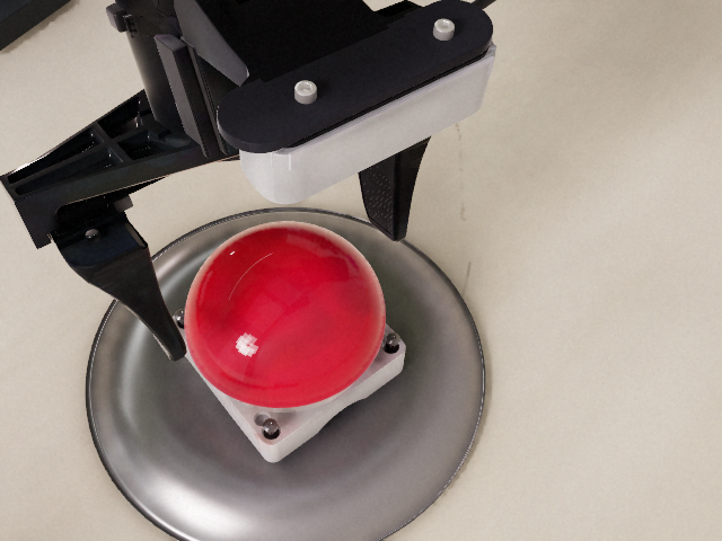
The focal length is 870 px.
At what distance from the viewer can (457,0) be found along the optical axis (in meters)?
0.246

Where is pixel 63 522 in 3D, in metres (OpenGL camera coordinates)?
(-0.136, -0.115, -0.398)

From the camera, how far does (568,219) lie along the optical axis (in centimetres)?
50.5

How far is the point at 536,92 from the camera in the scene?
561mm

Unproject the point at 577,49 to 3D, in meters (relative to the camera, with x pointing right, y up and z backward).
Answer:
(0.145, 0.149, -0.585)

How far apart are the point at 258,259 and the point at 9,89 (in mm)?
276

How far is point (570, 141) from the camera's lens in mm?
538

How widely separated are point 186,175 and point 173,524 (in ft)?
0.689

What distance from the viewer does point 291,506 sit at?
0.388 metres

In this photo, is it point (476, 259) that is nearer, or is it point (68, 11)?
point (476, 259)

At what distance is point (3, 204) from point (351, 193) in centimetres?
19.9

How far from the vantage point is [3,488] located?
40.6 centimetres

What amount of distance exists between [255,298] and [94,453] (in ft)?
0.419

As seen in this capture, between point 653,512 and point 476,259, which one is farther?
point 476,259

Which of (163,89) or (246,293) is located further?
(246,293)

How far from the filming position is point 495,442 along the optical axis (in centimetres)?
42.7

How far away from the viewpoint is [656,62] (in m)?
0.580
